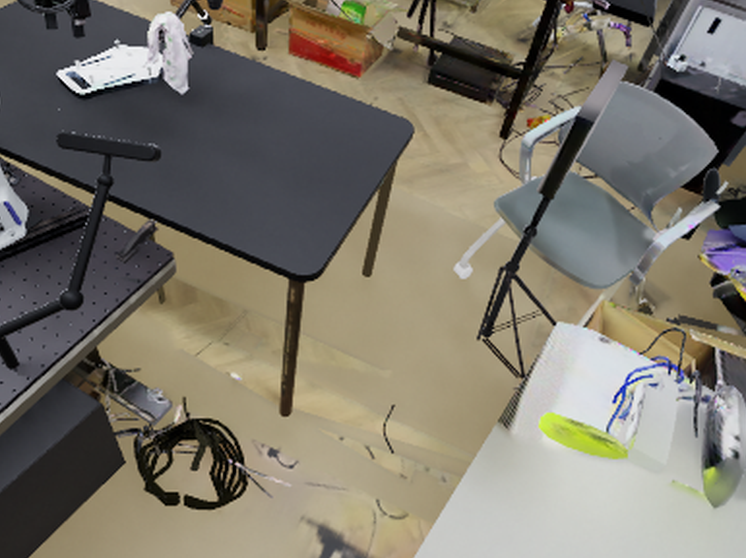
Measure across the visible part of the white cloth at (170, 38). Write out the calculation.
Real size: about 17.5 cm
Endpoints: (167, 82), (172, 13)
Size in the image = sqrt((172 - 167)^2 + (82 - 13)^2) = 69 px
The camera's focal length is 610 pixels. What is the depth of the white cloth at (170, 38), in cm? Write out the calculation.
Distance from the camera = focal length * real size / size in the image = 610 * 17.5 / 69 = 154.7 cm
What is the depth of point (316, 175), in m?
1.608
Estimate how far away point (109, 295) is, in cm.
124.9
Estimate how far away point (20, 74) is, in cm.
167.0
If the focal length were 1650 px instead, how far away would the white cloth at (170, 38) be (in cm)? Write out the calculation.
Distance from the camera = focal length * real size / size in the image = 1650 * 17.5 / 69 = 418.5 cm
